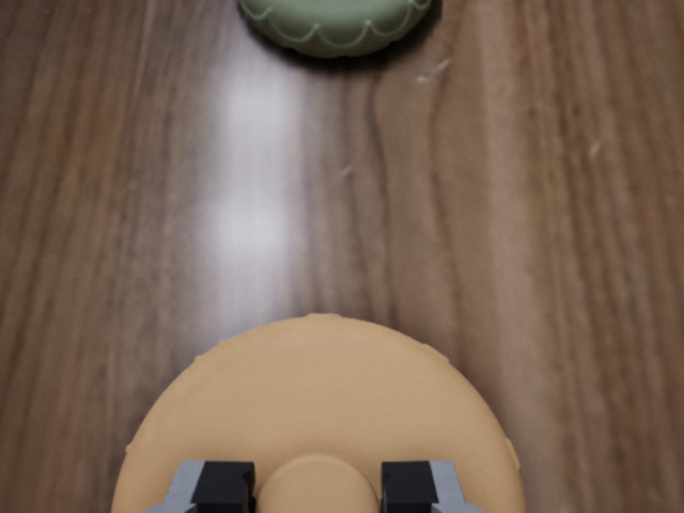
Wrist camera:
Less than 7cm from the camera: is that where the spot at (228, 420) is?
=> No
Give me the depth of the spot at (60, 362).
=> 17.6cm
Tell me if the spot at (532, 399) is farther away than the spot at (29, 102).
=> No
Distance from the spot at (253, 445) to the spot at (79, 151)?
=> 10.4cm
Which of these two is further from the camera: the spot at (394, 308), the spot at (253, 445)?
=> The spot at (394, 308)
